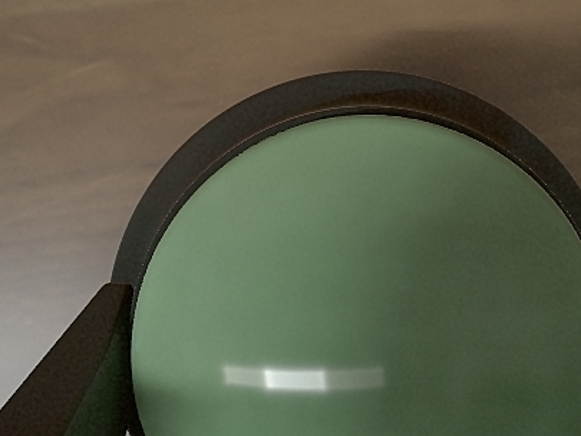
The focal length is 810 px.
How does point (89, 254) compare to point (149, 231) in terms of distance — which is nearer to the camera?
point (149, 231)

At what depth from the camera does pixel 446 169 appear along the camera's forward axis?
11.1 cm

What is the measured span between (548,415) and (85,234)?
129 mm

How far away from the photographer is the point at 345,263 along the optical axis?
0.108 metres

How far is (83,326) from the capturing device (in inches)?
4.73

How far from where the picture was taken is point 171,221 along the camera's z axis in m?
0.123

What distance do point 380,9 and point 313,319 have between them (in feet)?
0.370

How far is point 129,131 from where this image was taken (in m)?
0.202

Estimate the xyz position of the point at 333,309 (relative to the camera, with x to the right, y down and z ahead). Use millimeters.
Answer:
(6, 12, 107)

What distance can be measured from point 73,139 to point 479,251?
125 mm

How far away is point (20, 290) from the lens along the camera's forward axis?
205mm

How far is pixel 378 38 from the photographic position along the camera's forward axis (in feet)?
0.650

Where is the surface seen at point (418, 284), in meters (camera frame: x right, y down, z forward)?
(0.017, 0.009, 0.107)

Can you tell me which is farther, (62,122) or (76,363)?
(62,122)

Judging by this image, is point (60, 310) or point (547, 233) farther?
point (60, 310)

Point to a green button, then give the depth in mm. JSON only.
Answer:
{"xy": [399, 320], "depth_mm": 107}

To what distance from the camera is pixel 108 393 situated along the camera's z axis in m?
0.119
